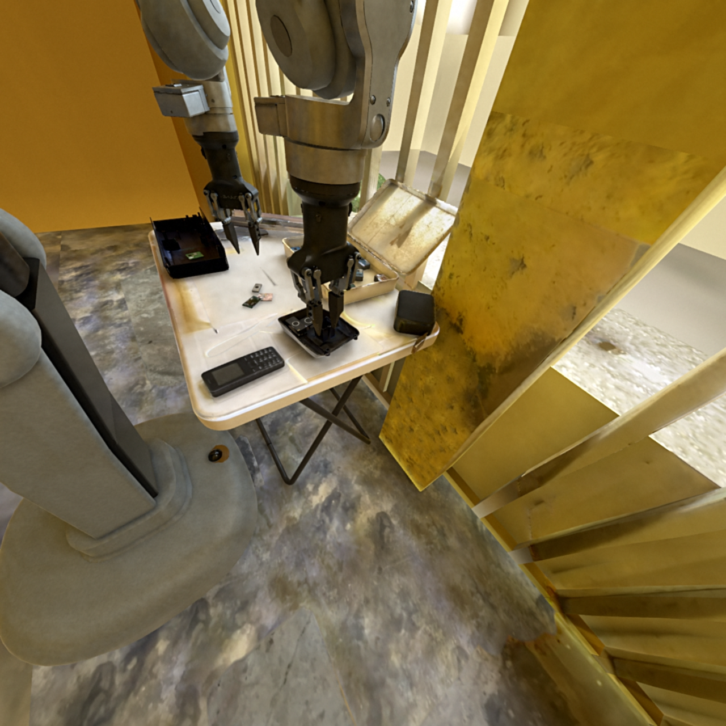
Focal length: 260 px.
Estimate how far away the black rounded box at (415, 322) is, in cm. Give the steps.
True span ≈ 8.0 cm
Edge pixels: (394, 319), (434, 325)
Apparent span = √((434 - 394)² + (325 - 319)²) = 40 px
Depth = focal length × true span / apparent span = 260 × 8.0 / 40 = 52.0 cm
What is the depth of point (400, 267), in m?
0.663
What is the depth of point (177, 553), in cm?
65.0
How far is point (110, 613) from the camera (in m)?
0.574
